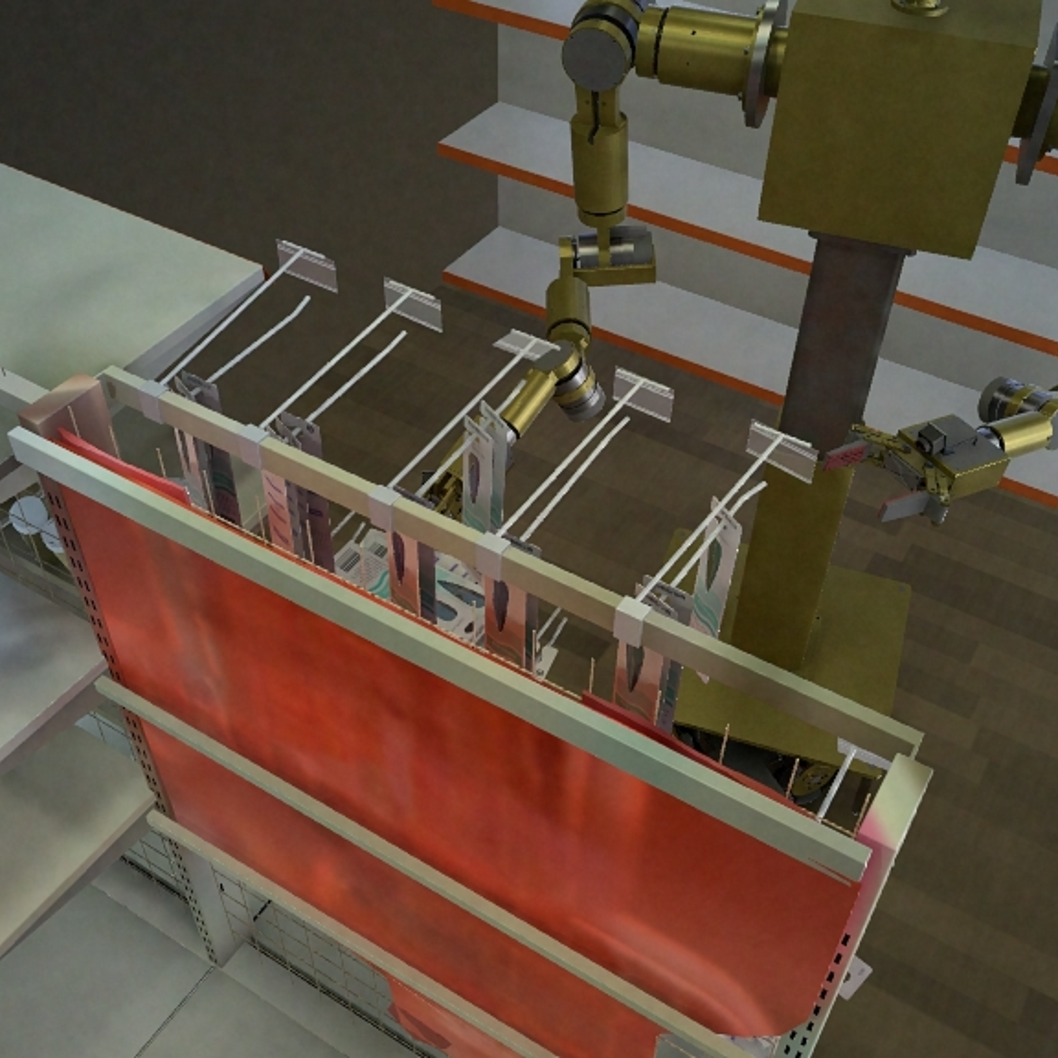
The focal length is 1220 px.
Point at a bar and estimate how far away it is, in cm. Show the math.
Position in the image: (849, 717)
Edges: (643, 627), (916, 751)
Apparent span = sqrt((916 - 643)^2 + (751 - 627)^2) = 300 px
Actual span: about 24.4 cm
Distance from the camera = focal length * actual span / apparent span = 1220 * 24.4 / 300 = 99.2 cm
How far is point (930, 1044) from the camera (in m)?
2.105
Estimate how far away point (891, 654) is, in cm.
237.2
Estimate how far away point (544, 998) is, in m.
1.390
